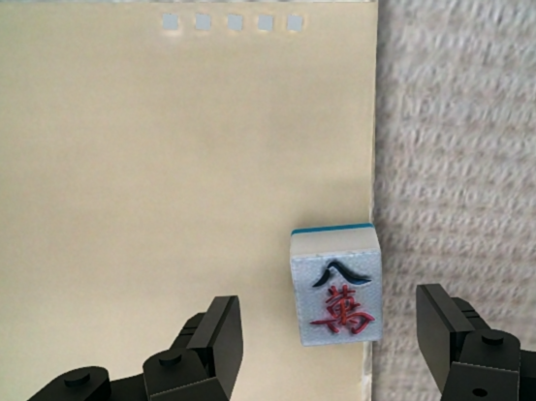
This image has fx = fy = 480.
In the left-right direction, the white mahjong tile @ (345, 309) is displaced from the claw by 0.3 in right.
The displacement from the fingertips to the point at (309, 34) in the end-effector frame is 0.2 in left, 3.5 in up and 0.6 in forward.
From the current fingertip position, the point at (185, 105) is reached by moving 1.9 in left, 2.7 in up and 0.8 in forward.
